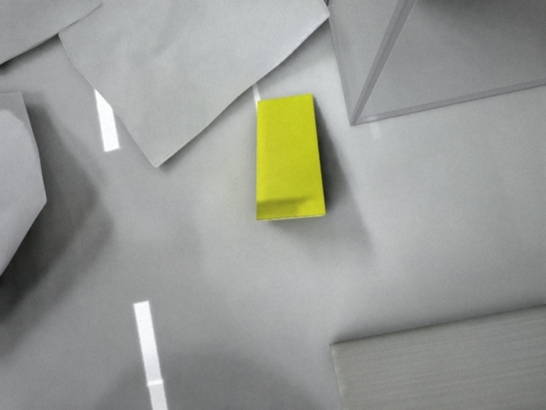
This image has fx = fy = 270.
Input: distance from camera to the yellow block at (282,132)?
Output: 13.4 cm.
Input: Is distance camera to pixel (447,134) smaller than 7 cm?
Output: No.
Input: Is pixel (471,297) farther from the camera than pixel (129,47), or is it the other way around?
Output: Pixel (129,47).
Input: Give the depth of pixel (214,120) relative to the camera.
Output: 15.0 cm.
